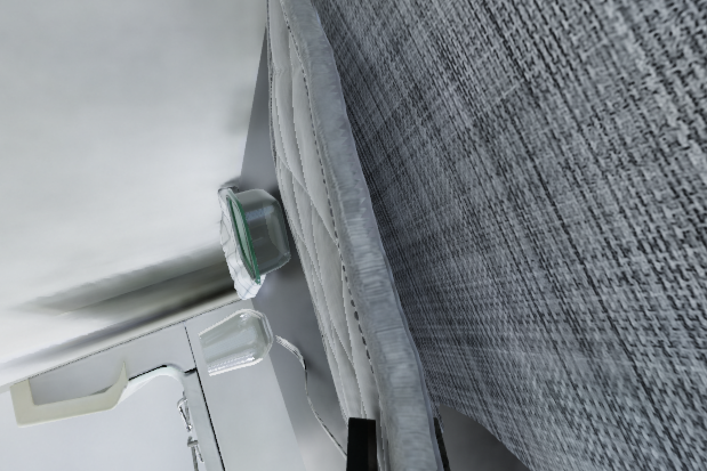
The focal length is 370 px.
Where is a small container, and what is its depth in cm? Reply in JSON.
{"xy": [257, 202], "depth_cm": 35.0}
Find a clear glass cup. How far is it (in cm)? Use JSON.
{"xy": [239, 329], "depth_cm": 58.2}
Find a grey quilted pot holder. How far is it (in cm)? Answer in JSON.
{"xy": [316, 170], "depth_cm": 11.0}
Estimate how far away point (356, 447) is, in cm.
8.4
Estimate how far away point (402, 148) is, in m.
0.156
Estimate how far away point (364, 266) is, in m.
0.084
